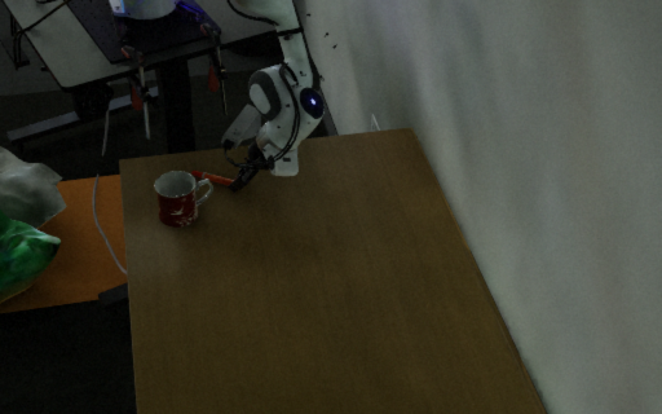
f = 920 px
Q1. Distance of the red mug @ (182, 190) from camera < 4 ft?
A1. no

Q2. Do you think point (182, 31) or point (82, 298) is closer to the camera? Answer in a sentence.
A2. Depth-wise, of point (182, 31) and point (82, 298), the nearer is point (182, 31).

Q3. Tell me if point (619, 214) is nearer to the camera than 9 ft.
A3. yes

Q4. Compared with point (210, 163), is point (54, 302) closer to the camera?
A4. no

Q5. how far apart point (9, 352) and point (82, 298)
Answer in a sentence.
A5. Between point (9, 352) and point (82, 298), the distance is 0.9 ft.

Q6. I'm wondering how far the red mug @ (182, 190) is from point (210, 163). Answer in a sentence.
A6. The real-world distance between point (210, 163) and the red mug @ (182, 190) is approximately 0.5 ft.

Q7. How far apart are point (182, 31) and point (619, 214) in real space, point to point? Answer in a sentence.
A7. The actual distance between point (182, 31) and point (619, 214) is close to 4.5 ft.

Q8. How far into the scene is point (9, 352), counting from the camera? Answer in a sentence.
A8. From the lens, point (9, 352) is about 9.1 ft away.

